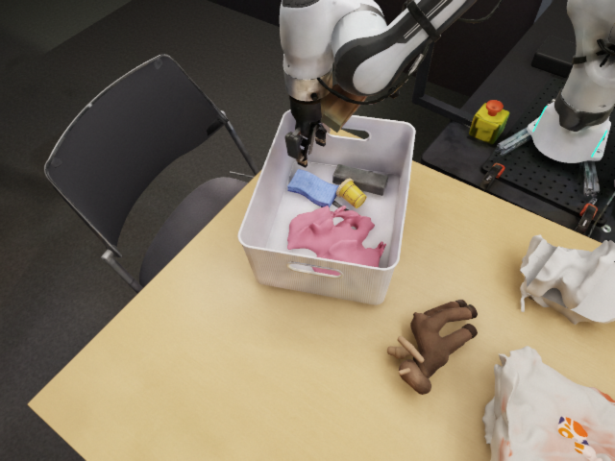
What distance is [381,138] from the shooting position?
3.489 ft

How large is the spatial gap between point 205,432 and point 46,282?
1.686 metres

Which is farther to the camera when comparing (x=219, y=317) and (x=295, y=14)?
(x=219, y=317)

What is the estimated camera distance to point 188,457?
781mm

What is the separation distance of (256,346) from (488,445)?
1.431 ft

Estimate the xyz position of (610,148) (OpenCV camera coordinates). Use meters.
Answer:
(0.780, -0.211, 1.207)

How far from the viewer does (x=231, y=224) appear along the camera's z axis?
106.7 centimetres

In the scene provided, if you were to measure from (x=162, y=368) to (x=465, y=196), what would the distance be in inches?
29.70

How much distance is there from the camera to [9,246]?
227.0 centimetres

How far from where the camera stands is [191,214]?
1.359 metres

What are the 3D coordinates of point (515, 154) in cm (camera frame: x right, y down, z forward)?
(53.7, -19.7, 121.1)

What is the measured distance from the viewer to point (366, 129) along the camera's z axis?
1053mm

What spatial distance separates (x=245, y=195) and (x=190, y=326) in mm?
344

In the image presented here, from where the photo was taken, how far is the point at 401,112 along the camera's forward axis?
8.976ft

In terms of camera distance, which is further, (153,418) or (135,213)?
(135,213)

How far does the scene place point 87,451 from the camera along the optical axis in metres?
0.791

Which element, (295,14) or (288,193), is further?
(288,193)
